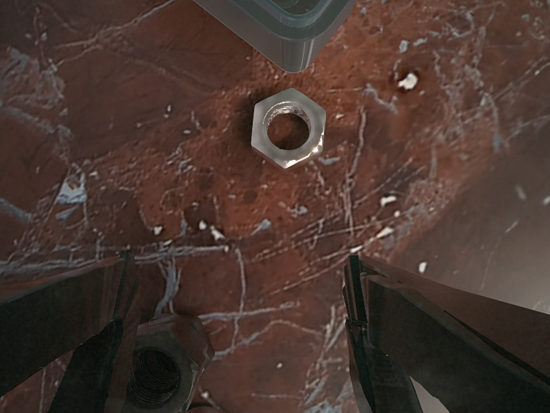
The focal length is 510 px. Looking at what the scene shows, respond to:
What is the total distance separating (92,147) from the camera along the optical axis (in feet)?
0.581

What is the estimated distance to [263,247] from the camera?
6.86 inches

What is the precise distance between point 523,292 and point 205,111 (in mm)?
126

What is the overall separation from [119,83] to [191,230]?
0.190 feet

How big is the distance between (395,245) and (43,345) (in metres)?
0.133

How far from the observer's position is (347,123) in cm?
17.7

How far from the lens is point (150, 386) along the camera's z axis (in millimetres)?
149

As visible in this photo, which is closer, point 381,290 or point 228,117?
point 381,290

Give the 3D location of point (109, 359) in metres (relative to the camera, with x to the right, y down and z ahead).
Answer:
(-0.029, 0.027, 0.088)

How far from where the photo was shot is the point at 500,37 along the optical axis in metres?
0.178

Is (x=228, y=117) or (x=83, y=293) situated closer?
(x=83, y=293)

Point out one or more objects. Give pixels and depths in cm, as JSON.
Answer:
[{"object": "silver nut", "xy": [281, 103], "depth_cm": 16.4}]

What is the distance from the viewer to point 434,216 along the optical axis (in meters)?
0.174

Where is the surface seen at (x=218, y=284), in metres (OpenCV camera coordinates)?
(-0.019, 0.027, 0.174)

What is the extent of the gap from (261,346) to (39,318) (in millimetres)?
120

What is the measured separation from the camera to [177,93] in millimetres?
178

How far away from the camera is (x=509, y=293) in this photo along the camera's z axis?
0.172m
